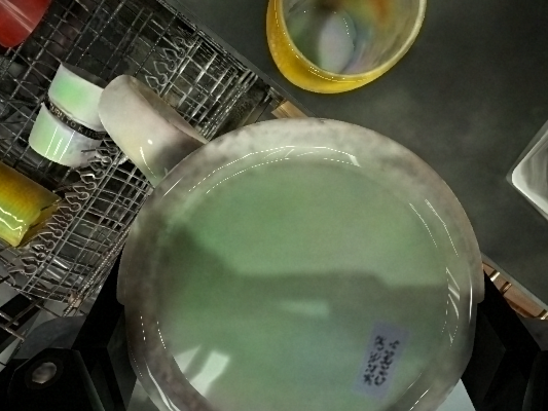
The distance between the lens and the dishwasher wire rack @ (28, 91) is 546mm.
The surface at (304, 277) lies at roughly 87mm from the camera.
The estimated depth of the surface at (349, 43) from the camera is 317mm.
Of the surface at (461, 121) and the surface at (180, 272), the lower depth value goes to the surface at (180, 272).
In this image, the depth of the surface at (131, 237) is roughly 82mm.
From where the picture was taken, the surface at (205, 407) is about 90mm away.
Seen from the camera, the surface at (436, 274) lies at a depth of 88mm.
Between the dishwasher wire rack @ (28, 91) and the surface at (349, 43), the distance is 469mm.
